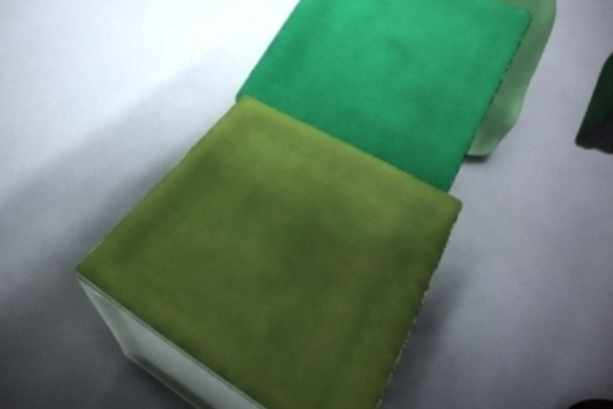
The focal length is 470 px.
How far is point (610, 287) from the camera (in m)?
0.147
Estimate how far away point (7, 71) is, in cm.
18.6
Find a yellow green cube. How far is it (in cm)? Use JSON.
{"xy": [287, 333], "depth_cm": 7.7}
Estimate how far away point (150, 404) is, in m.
0.116
